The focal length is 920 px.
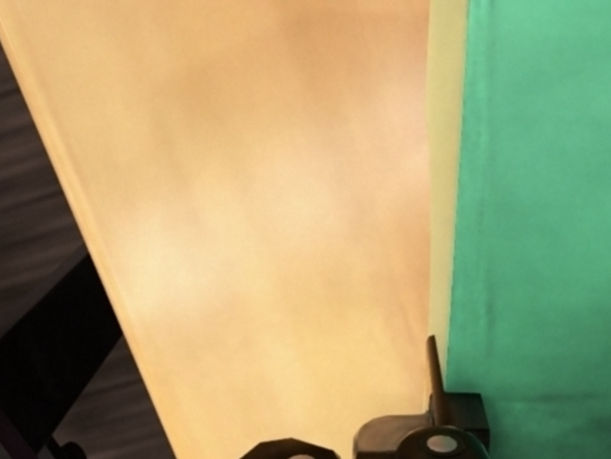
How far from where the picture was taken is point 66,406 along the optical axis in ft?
2.305

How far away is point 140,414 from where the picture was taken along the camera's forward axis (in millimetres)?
1488

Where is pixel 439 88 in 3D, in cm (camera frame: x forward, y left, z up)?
(16.6, -2.4, 2.6)

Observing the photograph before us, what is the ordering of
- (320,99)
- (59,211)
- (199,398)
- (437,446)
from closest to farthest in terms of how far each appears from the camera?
(437,446) → (320,99) → (199,398) → (59,211)

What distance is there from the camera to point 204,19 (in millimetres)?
259

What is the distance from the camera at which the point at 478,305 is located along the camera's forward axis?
0.135 metres

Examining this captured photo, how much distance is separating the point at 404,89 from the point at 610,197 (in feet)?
0.444

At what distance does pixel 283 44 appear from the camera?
25.9 cm

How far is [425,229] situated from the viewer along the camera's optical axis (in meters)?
0.270

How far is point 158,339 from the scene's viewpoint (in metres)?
0.288

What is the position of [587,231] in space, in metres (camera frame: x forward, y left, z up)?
(0.131, -0.041, 0.000)

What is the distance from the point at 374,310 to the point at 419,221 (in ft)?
0.102

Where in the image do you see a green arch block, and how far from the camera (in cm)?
(517, 48), 12.5 cm

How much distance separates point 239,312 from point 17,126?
1.162 m

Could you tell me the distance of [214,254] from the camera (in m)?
0.279

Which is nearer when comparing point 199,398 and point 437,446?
point 437,446

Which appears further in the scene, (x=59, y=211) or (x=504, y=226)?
(x=59, y=211)

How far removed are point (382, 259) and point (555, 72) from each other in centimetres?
15.3
